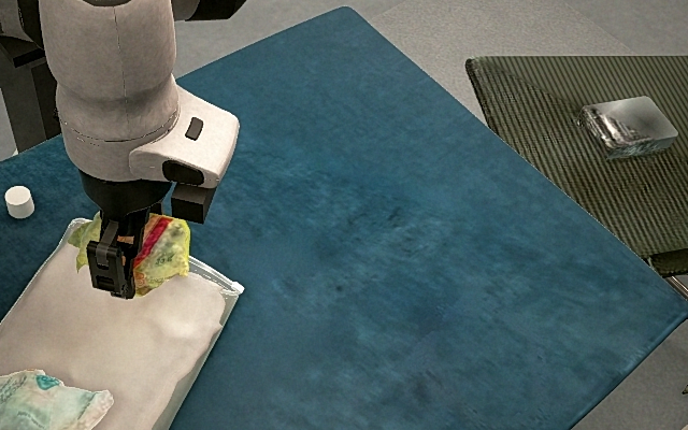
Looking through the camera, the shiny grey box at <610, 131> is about 1.44 m away.
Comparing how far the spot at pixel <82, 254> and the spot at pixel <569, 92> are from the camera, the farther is the spot at pixel <569, 92>.
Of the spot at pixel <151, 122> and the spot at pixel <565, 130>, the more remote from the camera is the spot at pixel <565, 130>.
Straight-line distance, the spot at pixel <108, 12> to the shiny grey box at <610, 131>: 1.10 m.
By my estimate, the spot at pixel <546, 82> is 1.54 m from the camera.
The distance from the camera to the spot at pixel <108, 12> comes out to 0.52 m.
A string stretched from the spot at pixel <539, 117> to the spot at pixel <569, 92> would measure 0.10 m.
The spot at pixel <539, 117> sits 1.48 m from the camera.
